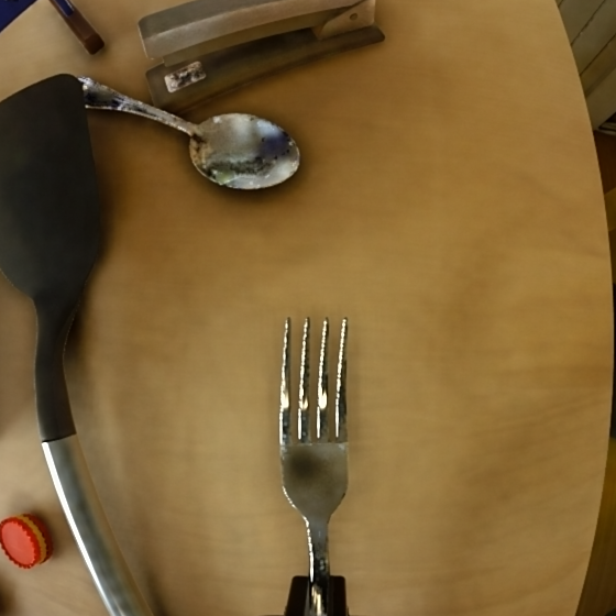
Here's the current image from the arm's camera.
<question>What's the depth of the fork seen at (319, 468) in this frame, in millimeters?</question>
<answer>The camera is 150 mm from the fork seen at (319, 468).</answer>
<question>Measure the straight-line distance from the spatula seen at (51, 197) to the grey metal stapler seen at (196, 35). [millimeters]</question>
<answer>approx 109 mm</answer>
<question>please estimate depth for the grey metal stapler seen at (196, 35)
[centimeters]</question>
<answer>17.1 cm, roughly.</answer>
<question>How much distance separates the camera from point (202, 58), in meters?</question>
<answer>Around 0.209 m.</answer>
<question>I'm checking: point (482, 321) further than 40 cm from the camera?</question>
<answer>no</answer>
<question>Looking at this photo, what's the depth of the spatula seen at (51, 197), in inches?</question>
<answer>Depth: 7.2 in.</answer>
